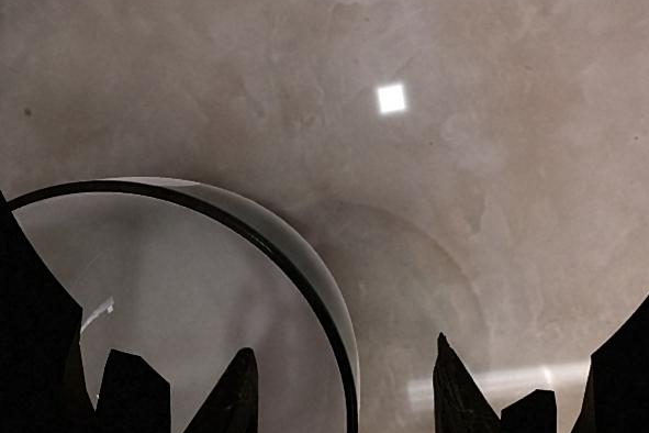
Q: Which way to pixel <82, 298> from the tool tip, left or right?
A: left
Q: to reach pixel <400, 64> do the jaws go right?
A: yes
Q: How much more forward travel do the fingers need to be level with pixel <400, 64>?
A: ~8.5 cm
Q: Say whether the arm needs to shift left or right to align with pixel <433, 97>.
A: right
